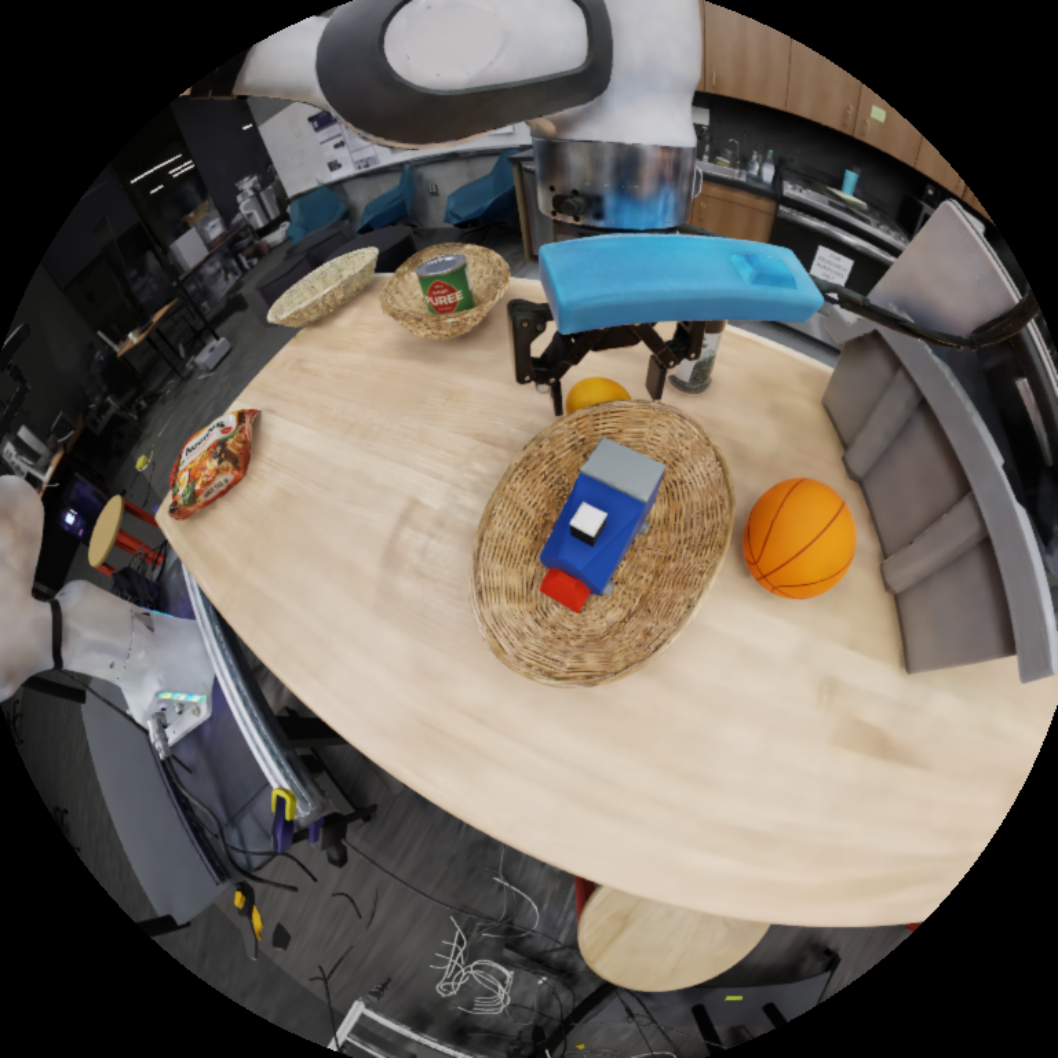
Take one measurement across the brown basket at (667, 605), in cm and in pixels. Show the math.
Actual span ~ 15.7 cm
Edge pixels: (494, 489), (708, 596)
Apparent span = sqrt((708 - 494)**2 + (596 - 489)**2) = 239 px
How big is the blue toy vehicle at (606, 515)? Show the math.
Actual span ~ 11.5 cm
Edge pixels: (564, 606), (636, 451)
Apparent span = sqrt((636 - 564)**2 + (606 - 451)**2) = 171 px
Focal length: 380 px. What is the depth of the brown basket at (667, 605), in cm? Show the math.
Distance = focal length * actual span / apparent span = 380 * 15.7 / 239 = 25.0 cm
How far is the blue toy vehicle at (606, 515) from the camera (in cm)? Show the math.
Distance = focal length * actual span / apparent span = 380 * 11.5 / 171 = 25.6 cm
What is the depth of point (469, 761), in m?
0.237
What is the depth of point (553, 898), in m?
0.844
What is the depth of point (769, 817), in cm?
18.5
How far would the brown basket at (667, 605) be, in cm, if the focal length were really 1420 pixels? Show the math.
Distance = focal length * actual span / apparent span = 1420 * 15.7 / 239 = 93.3 cm
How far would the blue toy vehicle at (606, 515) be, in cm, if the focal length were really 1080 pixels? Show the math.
Distance = focal length * actual span / apparent span = 1080 * 11.5 / 171 = 72.6 cm
